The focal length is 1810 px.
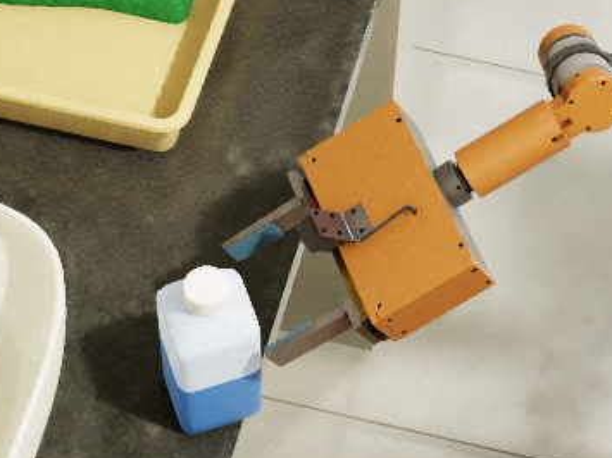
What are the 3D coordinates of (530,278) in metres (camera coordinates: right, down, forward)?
(0.301, 0.066, 2.427)

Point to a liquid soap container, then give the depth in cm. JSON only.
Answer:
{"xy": [214, 365], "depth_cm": 136.2}

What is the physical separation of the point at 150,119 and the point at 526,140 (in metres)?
0.364

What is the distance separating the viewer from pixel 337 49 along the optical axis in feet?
5.439

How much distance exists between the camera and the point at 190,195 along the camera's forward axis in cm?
156.8

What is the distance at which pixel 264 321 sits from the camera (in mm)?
1501

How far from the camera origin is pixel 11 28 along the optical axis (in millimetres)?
1662

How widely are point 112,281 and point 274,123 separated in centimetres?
21.0

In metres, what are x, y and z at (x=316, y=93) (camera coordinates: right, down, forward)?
(0.009, -0.122, 1.629)

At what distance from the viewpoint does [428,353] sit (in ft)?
7.751

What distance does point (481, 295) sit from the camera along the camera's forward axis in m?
2.411

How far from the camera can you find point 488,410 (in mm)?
2318

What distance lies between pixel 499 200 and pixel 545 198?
65 millimetres

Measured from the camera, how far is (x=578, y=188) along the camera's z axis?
2.507m

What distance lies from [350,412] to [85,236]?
84.0cm
